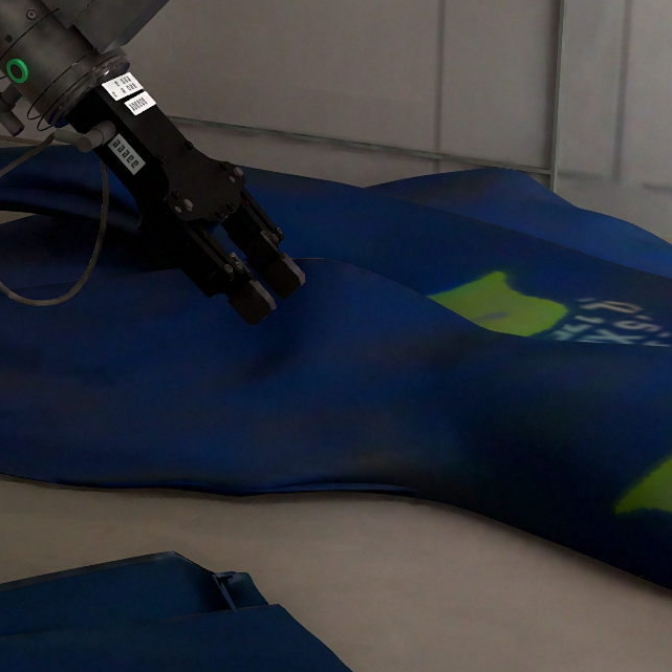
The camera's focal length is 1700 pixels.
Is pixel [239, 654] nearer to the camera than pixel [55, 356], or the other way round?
pixel [239, 654]
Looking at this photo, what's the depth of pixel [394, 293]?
around 1015 millimetres
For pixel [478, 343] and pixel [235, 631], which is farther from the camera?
pixel [478, 343]
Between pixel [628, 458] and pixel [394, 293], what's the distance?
around 215 millimetres
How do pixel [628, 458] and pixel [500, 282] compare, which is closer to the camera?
pixel [628, 458]
